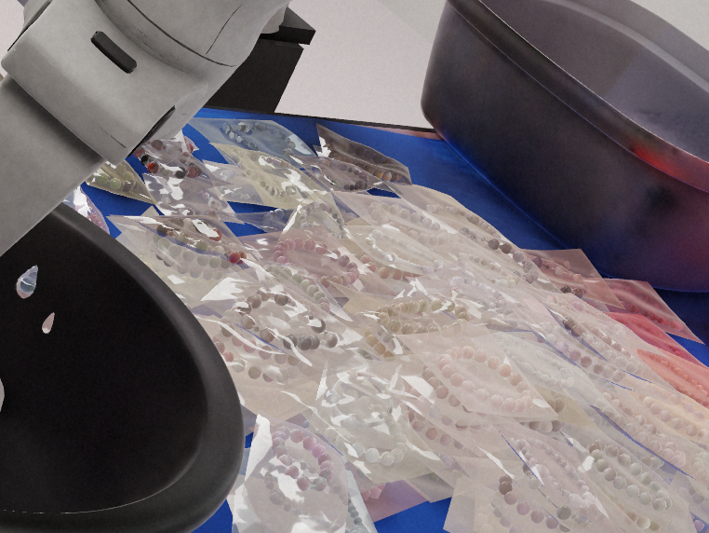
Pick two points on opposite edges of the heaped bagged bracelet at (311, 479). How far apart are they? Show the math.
Real size ≈ 5.7 cm
Edges: (246, 467), (347, 487)
Apparent size = √((347 - 246)² + (487 - 467)²) = 103 px
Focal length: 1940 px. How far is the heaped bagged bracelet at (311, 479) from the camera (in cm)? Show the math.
Distance = focal length · real size / apparent size = 1940 · 5.7 / 103 = 107.4 cm
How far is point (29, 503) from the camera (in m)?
0.98
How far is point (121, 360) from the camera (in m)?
1.01
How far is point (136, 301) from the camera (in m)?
1.01
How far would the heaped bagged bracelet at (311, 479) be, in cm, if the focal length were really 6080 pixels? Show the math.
Distance = focal length · real size / apparent size = 6080 · 5.7 / 103 = 336.5 cm
